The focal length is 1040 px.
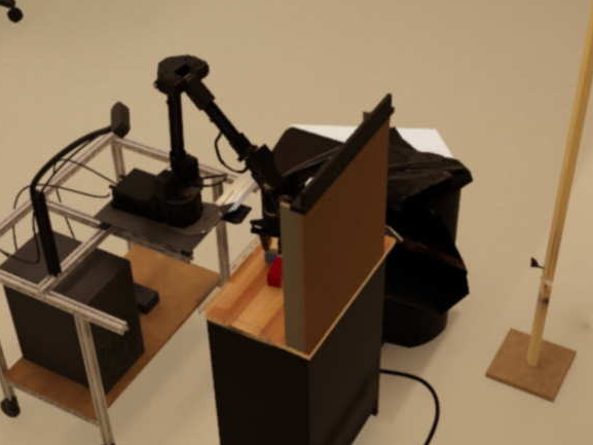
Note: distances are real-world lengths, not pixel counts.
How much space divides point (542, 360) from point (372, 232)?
0.807m

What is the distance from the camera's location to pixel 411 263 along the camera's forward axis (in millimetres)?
2510

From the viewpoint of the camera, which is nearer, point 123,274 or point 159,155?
point 123,274

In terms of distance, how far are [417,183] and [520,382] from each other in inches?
24.15

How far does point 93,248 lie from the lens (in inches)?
89.11

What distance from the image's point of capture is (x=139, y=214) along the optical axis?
2257 mm

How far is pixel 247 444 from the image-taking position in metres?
2.297

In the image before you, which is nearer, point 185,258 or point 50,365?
point 185,258

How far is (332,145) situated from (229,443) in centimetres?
78.2

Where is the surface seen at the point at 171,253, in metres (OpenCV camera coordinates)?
(-0.274, 0.067, 2.275)

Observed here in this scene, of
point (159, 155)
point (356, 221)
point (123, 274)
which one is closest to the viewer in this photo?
point (356, 221)

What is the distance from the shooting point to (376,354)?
7.894 feet

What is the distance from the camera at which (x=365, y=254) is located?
2.115 metres

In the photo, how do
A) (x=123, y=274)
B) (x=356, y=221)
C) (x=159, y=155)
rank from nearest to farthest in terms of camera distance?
(x=356, y=221) < (x=123, y=274) < (x=159, y=155)

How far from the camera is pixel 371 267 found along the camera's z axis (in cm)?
217.7

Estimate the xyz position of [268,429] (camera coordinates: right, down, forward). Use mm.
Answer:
(-59, 440, 2217)

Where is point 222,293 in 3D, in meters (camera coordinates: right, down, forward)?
(-0.152, 0.145, 2.137)

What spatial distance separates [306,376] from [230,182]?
1.991 feet

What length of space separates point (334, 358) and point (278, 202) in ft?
1.193

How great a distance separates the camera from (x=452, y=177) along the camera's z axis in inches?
97.20

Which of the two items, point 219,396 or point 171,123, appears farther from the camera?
point 219,396

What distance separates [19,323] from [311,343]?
2.562 ft

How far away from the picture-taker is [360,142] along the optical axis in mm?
1899
